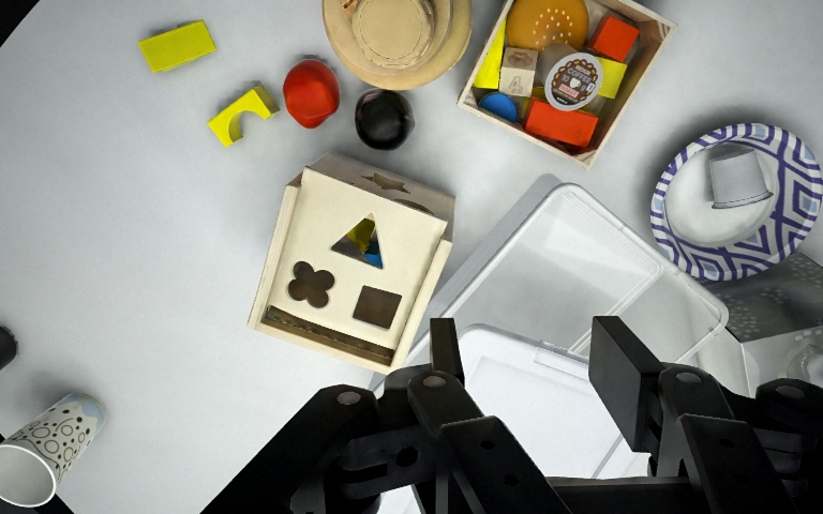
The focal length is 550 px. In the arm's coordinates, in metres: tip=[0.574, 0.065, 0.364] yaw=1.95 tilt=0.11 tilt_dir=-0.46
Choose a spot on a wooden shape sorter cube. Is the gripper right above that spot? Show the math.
Wooden shape sorter cube: at (378, 331)
Going straight down, the gripper lands at: (482, 138)
Offset right in the picture ≈ -0.090 m
Offset up in the picture ≈ -0.147 m
Picture right, in the arm's axes = (cos(yaw), sin(yaw)) = (cos(1.95), sin(1.95)) = (-0.370, 0.929)
Picture up, in the arm's axes = (-sin(yaw), cos(yaw)) = (-0.929, -0.370)
Move = offset right × picture right + offset up × picture up = -0.090 × (-0.370, 0.929) + (-0.147) × (-0.929, -0.370) = (0.170, -0.029) m
New position = tip + move = (0.574, 0.065) + (0.170, -0.029) = (0.744, 0.036) m
Distance to move = √(0.170² + (-0.029)²) = 0.172 m
Lined up (within 0.02 m)? 0.172 ≥ 0.02, so no
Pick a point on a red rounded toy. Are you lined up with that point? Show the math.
Red rounded toy: at (316, 103)
Going straight down, the gripper lands at: (482, 138)
Offset right in the picture ≈ -0.152 m
Offset up in the picture ≈ 0.039 m
Picture right, in the arm's axes = (cos(yaw), sin(yaw)) = (cos(1.95), sin(1.95)) = (-0.370, 0.929)
Picture up, in the arm's axes = (-sin(yaw), cos(yaw)) = (-0.929, -0.370)
Move = offset right × picture right + offset up × picture up = -0.152 × (-0.370, 0.929) + 0.039 × (-0.929, -0.370) = (0.020, -0.156) m
New position = tip + move = (0.574, 0.065) + (0.020, -0.156) = (0.594, -0.091) m
Distance to move = √(0.020² + (-0.156)²) = 0.157 m
Lined up (within 0.02 m)? 0.157 ≥ 0.02, so no
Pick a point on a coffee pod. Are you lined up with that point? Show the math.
Coffee pod: at (555, 63)
Going straight down, the gripper lands at: (482, 138)
Offset right in the picture ≈ 0.055 m
Offset up in the picture ≈ 0.072 m
Picture right, in the arm's axes = (cos(yaw), sin(yaw)) = (cos(1.95), sin(1.95)) = (-0.370, 0.929)
Picture up, in the arm's axes = (-sin(yaw), cos(yaw)) = (-0.929, -0.370)
Move = offset right × picture right + offset up × picture up = 0.055 × (-0.370, 0.929) + 0.072 × (-0.929, -0.370) = (-0.087, 0.024) m
New position = tip + move = (0.574, 0.065) + (-0.087, 0.024) = (0.487, 0.089) m
Distance to move = √((-0.087)² + 0.024²) = 0.090 m
Lined up (within 0.02 m)? 0.090 ≥ 0.02, so no
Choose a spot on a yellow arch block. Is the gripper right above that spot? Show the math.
Yellow arch block: at (228, 124)
Going straight down, the gripper lands at: (482, 138)
Offset right in the picture ≈ -0.244 m
Offset up in the picture ≈ 0.019 m
Picture right, in the arm's axes = (cos(yaw), sin(yaw)) = (cos(1.95), sin(1.95)) = (-0.370, 0.929)
Picture up, in the arm's axes = (-sin(yaw), cos(yaw)) = (-0.929, -0.370)
Move = offset right × picture right + offset up × picture up = -0.244 × (-0.370, 0.929) + 0.019 × (-0.929, -0.370) = (0.073, -0.234) m
New position = tip + move = (0.574, 0.065) + (0.073, -0.234) = (0.647, -0.169) m
Distance to move = √(0.073² + (-0.234)²) = 0.245 m
Lined up (within 0.02 m)? 0.245 ≥ 0.02, so no
